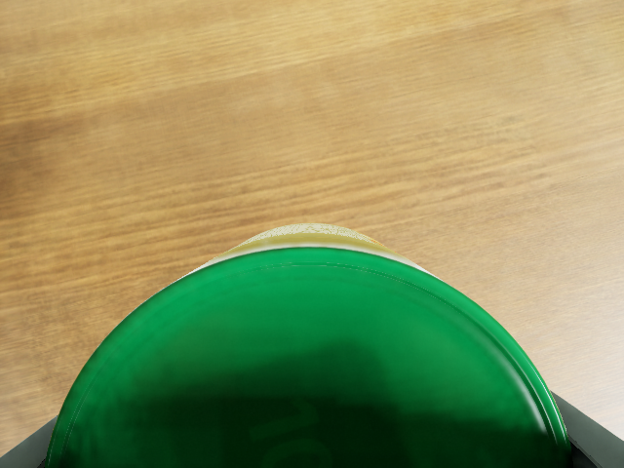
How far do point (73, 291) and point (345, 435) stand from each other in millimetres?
283

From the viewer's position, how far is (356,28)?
1.118 ft

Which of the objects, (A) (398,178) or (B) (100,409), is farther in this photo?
(A) (398,178)

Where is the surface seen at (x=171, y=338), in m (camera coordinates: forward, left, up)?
(0.071, 0.017, -0.013)

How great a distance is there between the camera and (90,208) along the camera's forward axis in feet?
1.066

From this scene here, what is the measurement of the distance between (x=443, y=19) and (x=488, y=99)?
55 millimetres

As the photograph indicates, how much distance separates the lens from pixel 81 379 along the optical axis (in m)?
0.071

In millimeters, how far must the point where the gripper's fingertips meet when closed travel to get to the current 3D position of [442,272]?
236

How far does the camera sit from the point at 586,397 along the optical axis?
0.321 m

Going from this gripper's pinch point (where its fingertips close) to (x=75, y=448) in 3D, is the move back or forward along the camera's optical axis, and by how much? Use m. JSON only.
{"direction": "back", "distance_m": 0.031}

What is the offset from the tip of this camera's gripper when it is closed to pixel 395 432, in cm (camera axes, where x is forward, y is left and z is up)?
(-3.1, -1.1, 0.6)

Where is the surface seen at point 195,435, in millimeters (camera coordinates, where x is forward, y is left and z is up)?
(72, 14, -25)

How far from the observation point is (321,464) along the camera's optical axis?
7.2cm

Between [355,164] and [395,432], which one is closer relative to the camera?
[395,432]

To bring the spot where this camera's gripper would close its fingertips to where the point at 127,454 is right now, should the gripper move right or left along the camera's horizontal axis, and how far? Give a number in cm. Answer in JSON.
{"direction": "left", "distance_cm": 2.2}

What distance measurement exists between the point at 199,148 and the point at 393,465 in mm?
280

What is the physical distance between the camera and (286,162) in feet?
1.086

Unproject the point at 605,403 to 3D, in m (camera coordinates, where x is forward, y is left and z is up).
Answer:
(0.321, -0.162, -0.094)

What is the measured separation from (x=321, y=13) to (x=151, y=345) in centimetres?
30.7

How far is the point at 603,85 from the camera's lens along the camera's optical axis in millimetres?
341

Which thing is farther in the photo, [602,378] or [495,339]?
[602,378]

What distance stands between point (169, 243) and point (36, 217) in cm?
7.5

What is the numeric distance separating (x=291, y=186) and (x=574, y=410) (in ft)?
0.842

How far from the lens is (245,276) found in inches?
2.77

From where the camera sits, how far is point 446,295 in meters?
0.070
